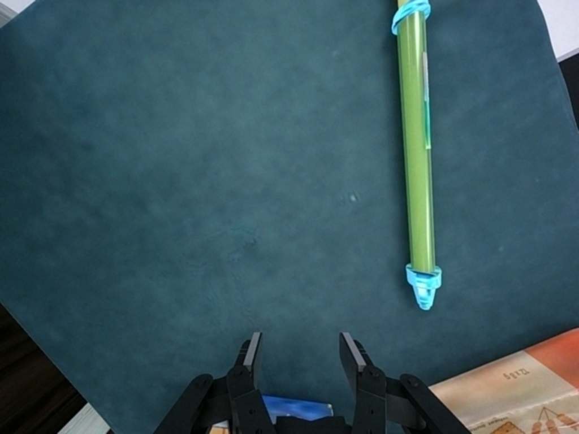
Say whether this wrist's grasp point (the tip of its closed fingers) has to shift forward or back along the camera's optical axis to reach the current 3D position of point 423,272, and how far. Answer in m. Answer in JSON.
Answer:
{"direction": "forward", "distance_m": 0.049}

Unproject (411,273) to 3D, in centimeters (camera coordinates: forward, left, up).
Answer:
(20.5, -13.4, -6.2)

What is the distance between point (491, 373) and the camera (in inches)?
9.14

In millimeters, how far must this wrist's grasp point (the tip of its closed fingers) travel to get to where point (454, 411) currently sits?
234

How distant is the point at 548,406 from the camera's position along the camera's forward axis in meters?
0.194

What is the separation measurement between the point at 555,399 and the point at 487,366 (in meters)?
0.052

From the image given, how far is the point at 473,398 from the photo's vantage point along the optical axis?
221mm

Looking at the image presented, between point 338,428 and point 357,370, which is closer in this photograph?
point 338,428

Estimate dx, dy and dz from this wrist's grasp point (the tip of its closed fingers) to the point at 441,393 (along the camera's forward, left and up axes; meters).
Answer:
(0.089, -0.185, -0.123)

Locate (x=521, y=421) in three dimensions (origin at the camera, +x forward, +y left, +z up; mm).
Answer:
(202, -251, -221)

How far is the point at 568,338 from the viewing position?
0.737 ft

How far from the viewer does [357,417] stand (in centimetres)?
7.8

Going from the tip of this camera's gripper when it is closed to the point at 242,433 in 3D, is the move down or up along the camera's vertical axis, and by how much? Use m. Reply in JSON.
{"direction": "up", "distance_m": 0.019}

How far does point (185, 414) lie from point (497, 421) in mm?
327

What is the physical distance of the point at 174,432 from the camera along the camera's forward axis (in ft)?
0.254

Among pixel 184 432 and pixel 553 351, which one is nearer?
pixel 184 432

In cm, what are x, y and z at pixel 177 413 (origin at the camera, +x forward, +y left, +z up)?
(8.5, 5.1, -9.0)

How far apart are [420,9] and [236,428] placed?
31.3 cm

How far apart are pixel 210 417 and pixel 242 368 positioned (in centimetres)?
2.4

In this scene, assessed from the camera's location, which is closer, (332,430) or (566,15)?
(332,430)

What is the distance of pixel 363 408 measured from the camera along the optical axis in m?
0.082

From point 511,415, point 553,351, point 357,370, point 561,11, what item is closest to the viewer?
point 357,370

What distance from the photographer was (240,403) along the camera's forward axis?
84mm

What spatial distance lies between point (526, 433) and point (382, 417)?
0.978 feet

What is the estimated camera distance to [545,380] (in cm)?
20.6

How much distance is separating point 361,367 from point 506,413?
23.9 centimetres

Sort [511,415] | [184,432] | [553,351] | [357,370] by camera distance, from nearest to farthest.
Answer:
[184,432], [357,370], [511,415], [553,351]
